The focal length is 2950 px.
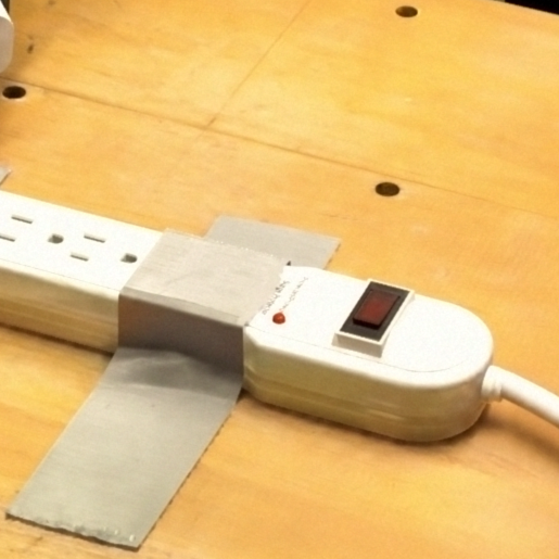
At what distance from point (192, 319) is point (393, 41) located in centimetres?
24.2

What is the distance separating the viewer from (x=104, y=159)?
3.719 feet

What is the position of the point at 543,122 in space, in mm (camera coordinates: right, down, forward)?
(104, -62, 1164)

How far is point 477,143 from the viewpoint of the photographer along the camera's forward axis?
1.150 m

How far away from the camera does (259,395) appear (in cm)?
101.0

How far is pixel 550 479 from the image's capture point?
0.986m

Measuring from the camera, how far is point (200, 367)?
1.016 meters

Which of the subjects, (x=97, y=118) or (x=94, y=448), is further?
(x=97, y=118)

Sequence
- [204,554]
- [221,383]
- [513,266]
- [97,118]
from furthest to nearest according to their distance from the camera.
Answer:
1. [97,118]
2. [513,266]
3. [221,383]
4. [204,554]

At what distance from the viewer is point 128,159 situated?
113.4 cm

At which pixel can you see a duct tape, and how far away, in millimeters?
(100, 481), 976 millimeters

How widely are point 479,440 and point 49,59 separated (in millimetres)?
287

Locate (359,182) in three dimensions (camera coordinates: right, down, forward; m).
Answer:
(0.031, -0.037, 1.126)

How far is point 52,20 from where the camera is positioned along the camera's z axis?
1.215 metres

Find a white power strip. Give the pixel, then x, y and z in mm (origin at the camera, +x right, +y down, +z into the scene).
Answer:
[310,314], at (11, 12, 1009)

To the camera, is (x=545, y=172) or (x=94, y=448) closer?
(x=94, y=448)

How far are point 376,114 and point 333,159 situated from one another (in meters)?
0.037

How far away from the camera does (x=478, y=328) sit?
39.68 inches

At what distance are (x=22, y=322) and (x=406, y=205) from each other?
6.43 inches
